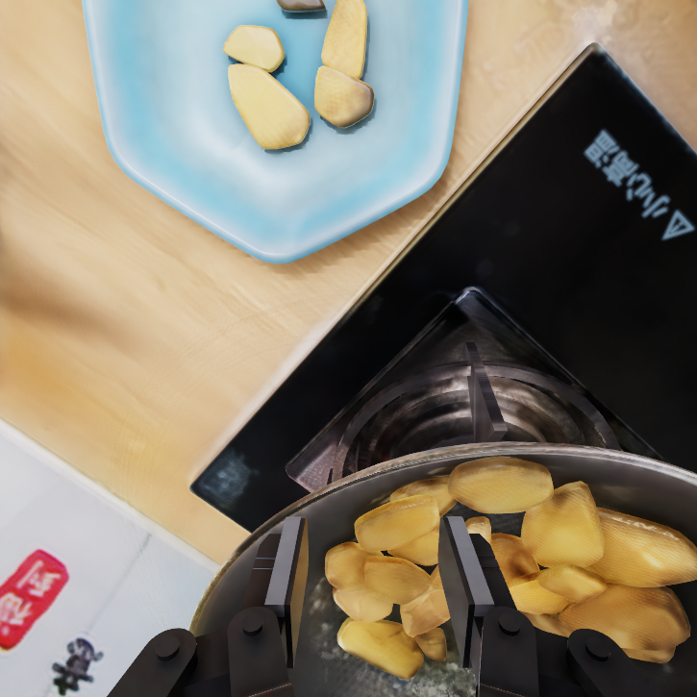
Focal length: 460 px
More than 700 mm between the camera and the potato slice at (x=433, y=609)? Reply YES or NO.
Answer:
NO.
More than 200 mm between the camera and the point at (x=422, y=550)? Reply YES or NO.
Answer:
YES.
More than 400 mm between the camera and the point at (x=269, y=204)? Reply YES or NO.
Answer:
NO.
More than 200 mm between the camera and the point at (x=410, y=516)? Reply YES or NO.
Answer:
YES.
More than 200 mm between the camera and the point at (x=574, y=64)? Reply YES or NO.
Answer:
YES.
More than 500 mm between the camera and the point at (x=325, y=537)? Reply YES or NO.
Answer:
NO.
